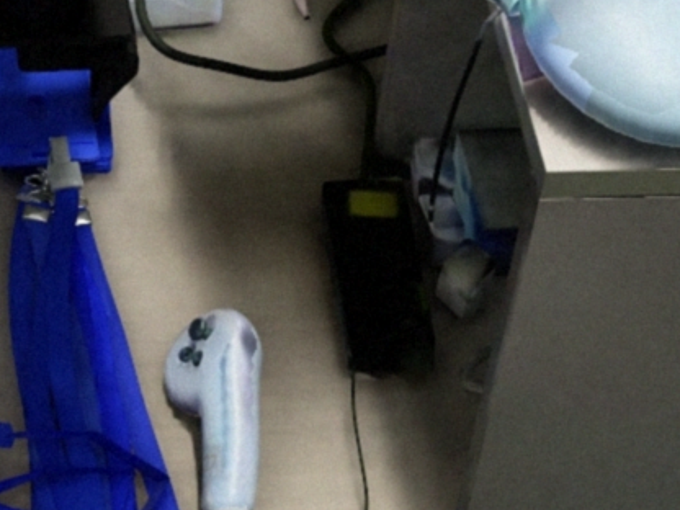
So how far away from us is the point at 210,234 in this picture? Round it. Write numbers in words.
five feet

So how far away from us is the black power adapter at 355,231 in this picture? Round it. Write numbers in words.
five feet

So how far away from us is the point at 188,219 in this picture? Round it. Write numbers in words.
five feet

